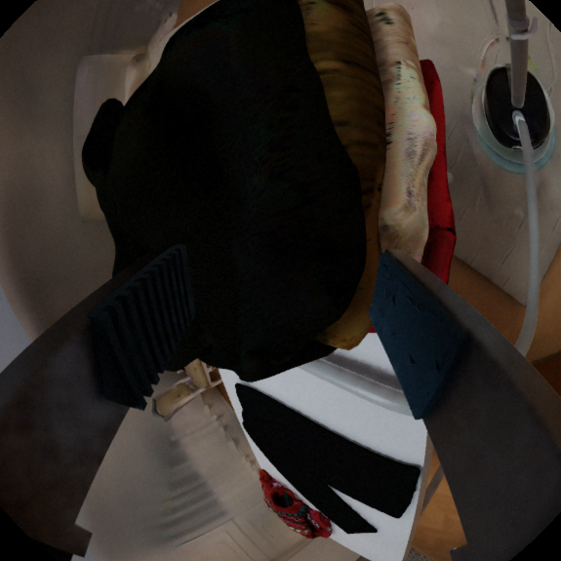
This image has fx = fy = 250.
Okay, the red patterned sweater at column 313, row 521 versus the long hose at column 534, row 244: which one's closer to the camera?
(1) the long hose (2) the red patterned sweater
1
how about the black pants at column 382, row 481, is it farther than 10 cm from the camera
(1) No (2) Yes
2
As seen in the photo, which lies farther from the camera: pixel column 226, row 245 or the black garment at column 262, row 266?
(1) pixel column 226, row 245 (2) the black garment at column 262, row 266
1
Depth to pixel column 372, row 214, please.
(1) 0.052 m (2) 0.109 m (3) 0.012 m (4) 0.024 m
2
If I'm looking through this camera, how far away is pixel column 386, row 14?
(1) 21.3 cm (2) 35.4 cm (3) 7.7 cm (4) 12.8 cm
3
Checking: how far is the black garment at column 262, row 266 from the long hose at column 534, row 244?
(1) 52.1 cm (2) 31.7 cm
1
